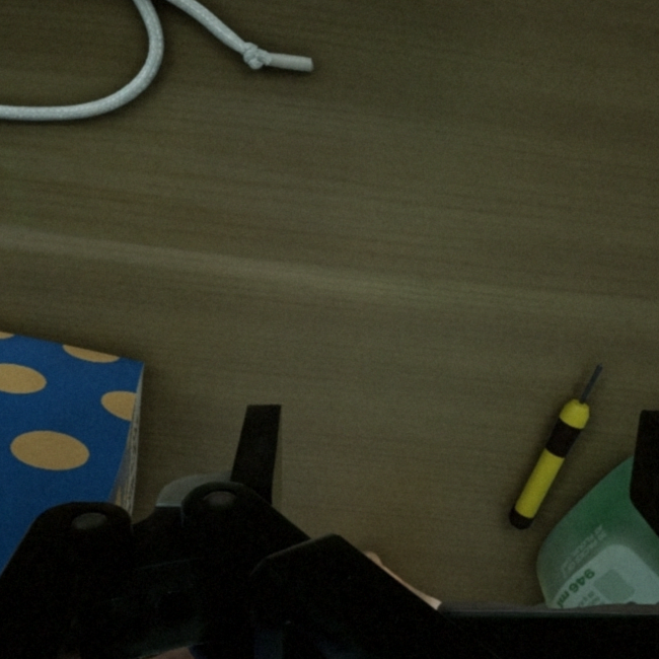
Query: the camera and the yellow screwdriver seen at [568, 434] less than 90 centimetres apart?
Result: yes
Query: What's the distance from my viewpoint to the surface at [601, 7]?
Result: about 33.8 centimetres
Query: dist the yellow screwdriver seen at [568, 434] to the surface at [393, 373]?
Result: about 9.6 centimetres
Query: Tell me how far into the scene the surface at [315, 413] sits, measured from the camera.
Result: about 41.1 centimetres
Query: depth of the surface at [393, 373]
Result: about 40.3 centimetres
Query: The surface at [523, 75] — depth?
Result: about 34.8 centimetres
